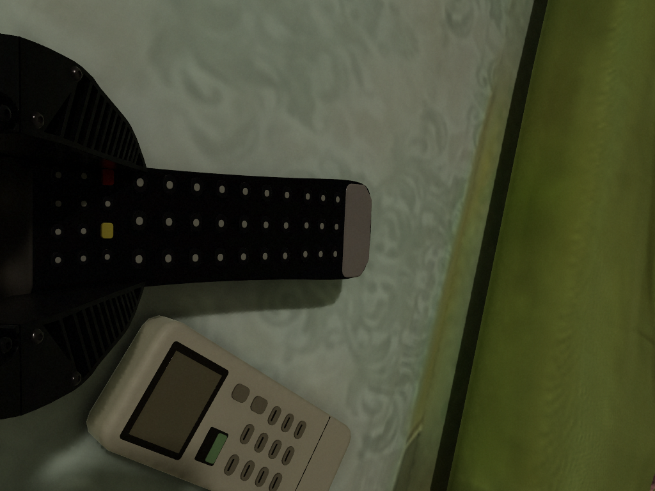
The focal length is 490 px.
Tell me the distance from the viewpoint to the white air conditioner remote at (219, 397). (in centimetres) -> Around 22.2cm.
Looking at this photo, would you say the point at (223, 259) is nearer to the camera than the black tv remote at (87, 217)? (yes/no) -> No.
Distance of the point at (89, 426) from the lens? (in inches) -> Around 7.8in.
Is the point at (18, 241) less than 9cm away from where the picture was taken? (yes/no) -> No.
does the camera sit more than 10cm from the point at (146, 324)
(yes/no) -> Yes.
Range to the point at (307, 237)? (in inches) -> Around 9.1in.
